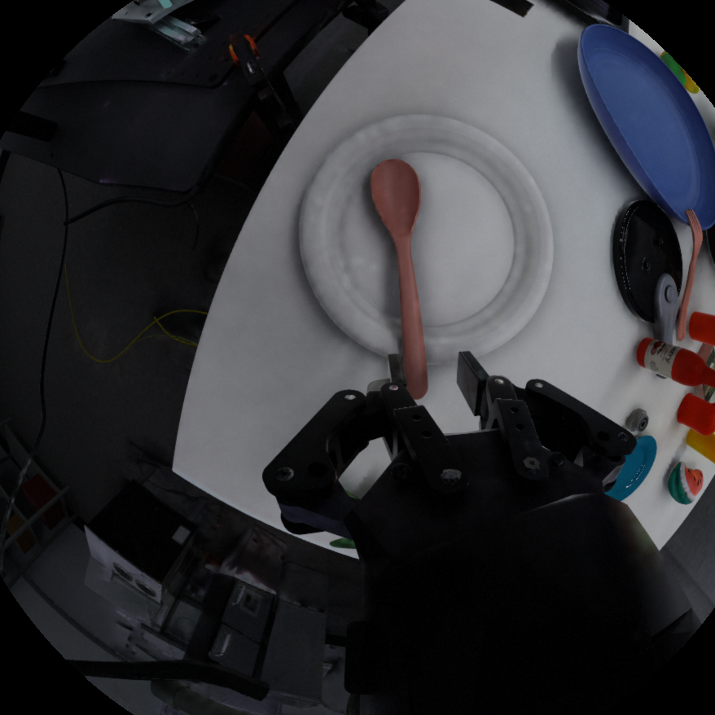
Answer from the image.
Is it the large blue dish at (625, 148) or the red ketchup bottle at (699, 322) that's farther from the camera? Ranking the large blue dish at (625, 148) and the red ketchup bottle at (699, 322) by depth, the farther comes out as the red ketchup bottle.
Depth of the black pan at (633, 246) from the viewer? The black pan at (633, 246) sits 6.4 inches from the camera.
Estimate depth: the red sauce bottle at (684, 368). The camera sees the red sauce bottle at (684, 368) at a depth of 5.3 inches.
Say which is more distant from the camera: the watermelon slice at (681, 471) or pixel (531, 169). Out of the watermelon slice at (681, 471) and pixel (531, 169), the one further from the camera is the watermelon slice at (681, 471).
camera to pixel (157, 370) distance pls Seen from the camera, pixel (157, 370) lies at a depth of 41.8 inches.
